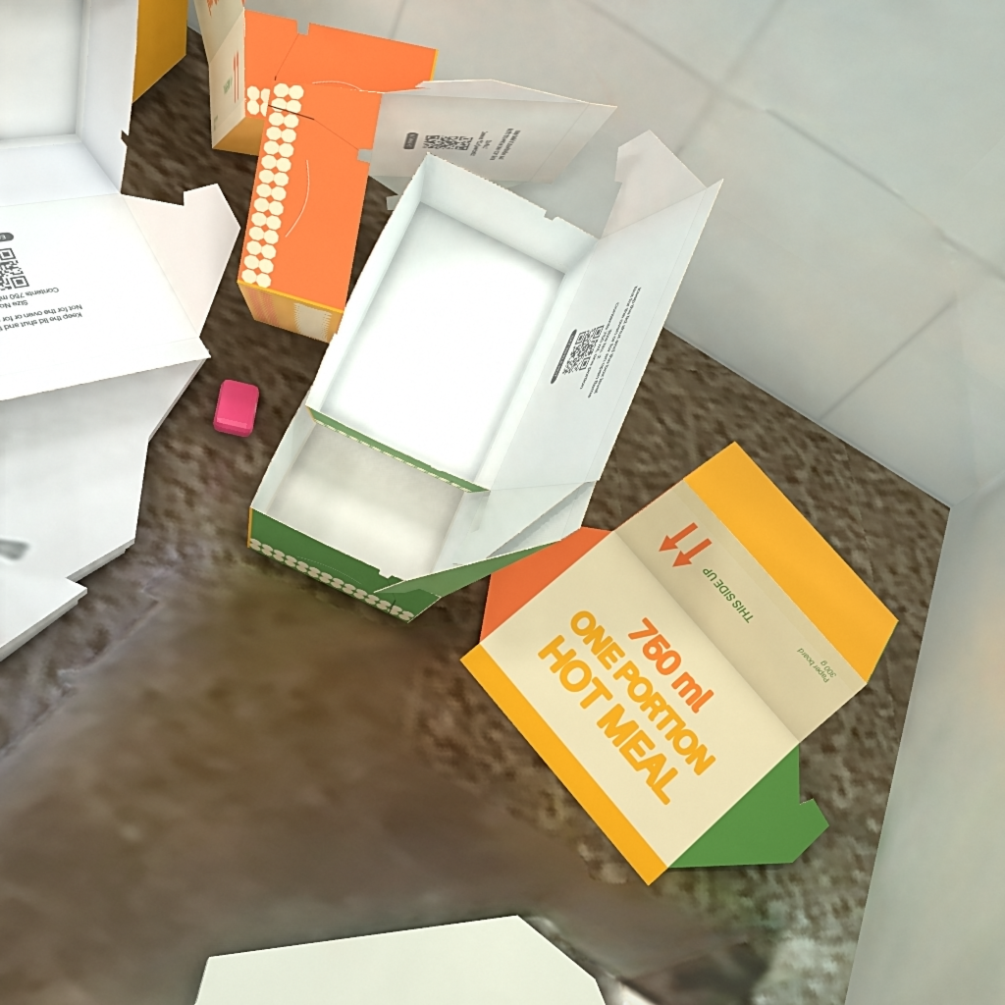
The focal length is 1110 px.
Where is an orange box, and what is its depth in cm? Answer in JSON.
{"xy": [315, 206], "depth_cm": 55.9}
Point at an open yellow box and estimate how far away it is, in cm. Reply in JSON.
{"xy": [639, 725], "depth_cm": 65.0}
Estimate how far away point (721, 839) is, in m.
0.640
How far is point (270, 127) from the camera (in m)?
0.557
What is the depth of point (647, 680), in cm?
65.7
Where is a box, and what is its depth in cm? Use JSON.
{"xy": [516, 313], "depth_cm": 69.9}
